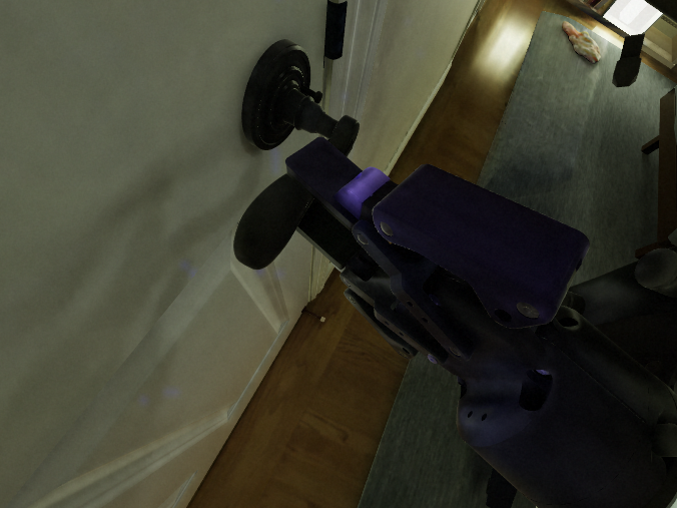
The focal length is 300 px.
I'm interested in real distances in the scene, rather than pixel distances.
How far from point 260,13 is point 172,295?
167 millimetres

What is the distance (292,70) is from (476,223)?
0.157 meters

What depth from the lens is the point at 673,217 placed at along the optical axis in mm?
985

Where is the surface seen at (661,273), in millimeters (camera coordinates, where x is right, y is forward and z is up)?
(146, 103, -8)

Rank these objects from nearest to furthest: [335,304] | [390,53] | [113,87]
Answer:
1. [113,87]
2. [390,53]
3. [335,304]

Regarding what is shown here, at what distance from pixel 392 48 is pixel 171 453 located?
1.956 feet

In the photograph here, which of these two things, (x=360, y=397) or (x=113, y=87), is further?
(x=360, y=397)

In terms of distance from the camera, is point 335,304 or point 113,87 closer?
point 113,87

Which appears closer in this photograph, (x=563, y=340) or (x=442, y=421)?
(x=563, y=340)

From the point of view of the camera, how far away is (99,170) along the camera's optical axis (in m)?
0.126

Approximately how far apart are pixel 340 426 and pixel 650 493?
3.231ft

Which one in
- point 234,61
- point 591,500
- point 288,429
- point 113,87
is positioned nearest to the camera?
point 591,500

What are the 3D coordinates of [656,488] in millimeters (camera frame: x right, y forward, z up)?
(102, 73, -74)

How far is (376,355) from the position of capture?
1.020 meters

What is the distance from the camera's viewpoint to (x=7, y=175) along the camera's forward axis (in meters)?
0.104

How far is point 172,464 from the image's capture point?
462mm

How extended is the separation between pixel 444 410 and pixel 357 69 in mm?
1049

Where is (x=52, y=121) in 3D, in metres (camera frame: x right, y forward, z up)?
(-0.076, 0.105, 0.038)

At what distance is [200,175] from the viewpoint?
0.580 feet

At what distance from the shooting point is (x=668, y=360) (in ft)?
0.332

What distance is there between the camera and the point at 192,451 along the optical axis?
1.789 ft

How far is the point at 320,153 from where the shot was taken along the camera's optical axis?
0.126 meters

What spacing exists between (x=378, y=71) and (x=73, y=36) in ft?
1.133
